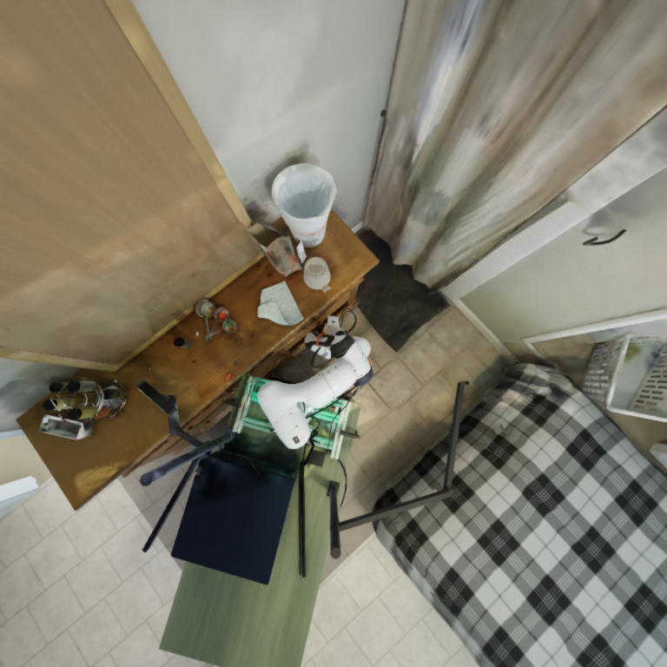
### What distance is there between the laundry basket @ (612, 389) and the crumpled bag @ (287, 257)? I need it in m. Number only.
1.88

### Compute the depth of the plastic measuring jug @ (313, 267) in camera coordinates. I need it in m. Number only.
1.27

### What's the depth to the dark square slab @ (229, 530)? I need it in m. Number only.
1.13

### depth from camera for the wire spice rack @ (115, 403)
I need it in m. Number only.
1.29

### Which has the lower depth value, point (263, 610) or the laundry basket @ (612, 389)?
point (263, 610)

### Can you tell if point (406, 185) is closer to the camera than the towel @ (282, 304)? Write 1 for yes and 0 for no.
0

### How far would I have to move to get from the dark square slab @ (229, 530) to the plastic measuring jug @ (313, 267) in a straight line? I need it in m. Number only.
1.14

